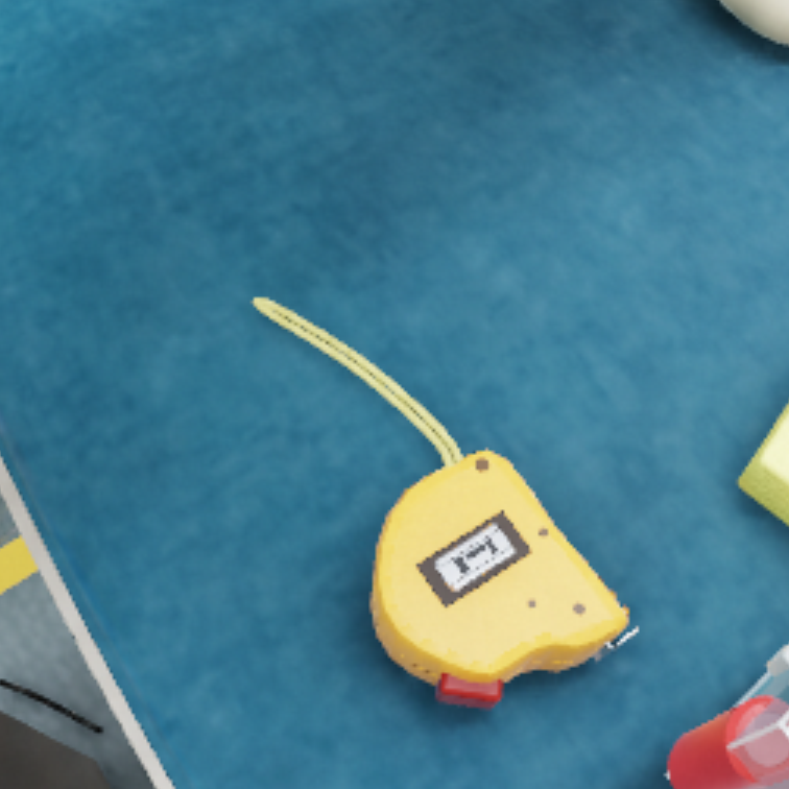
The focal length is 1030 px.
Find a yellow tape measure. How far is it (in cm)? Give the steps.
Position in the image: (452, 549)
Edges: (400, 497), (537, 669)
Span in pixels = √((537 − 400)² + (669 − 497)²) = 220 px
Physical span ≈ 7.2 cm
Depth = focal length × physical span ÷ span in pixels = 1030 × 7.2 ÷ 220 = 33.7 cm
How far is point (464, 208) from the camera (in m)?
0.414
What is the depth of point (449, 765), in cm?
32.9
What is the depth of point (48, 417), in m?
0.374
